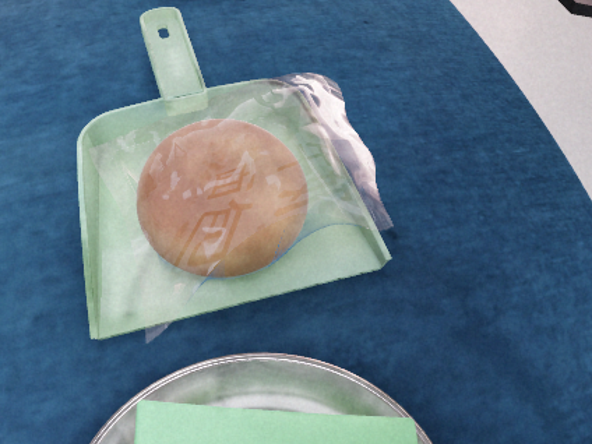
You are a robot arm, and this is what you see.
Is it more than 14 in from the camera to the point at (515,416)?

no

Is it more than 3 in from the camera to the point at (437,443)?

yes

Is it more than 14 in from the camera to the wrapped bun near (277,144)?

no

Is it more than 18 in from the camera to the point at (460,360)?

no

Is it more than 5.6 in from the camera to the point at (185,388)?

yes

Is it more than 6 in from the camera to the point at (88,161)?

yes

